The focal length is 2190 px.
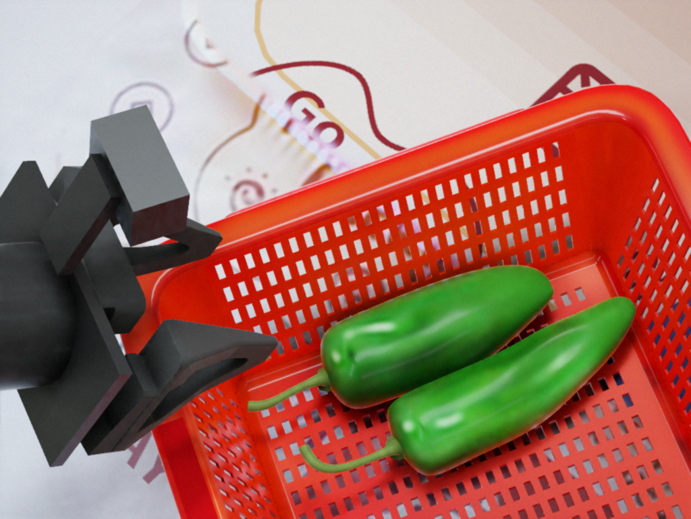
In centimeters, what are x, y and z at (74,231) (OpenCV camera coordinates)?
(-10.0, -1.0, 81.0)

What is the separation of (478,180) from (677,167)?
0.089 metres

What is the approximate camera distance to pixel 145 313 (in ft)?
3.141

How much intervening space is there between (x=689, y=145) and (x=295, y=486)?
0.786 ft

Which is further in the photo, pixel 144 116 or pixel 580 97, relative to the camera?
pixel 580 97

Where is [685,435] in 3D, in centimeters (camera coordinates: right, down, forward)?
(15.6, 8.1, 100.5)

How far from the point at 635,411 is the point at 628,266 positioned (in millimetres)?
68

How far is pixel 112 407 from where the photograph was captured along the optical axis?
2.834ft

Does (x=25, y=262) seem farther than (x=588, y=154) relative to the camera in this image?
No

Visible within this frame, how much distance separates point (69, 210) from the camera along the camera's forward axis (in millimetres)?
812

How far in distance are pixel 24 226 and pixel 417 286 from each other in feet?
0.756

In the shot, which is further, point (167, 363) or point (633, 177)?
point (633, 177)

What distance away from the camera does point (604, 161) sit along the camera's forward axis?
99.8 cm

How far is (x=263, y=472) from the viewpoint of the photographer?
1.015m

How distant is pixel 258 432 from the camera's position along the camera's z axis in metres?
1.028

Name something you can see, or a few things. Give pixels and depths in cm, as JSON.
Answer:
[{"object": "red plastic basket", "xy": [605, 190], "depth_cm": 101.4}]

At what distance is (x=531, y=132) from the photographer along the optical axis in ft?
3.203

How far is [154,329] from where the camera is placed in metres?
0.954
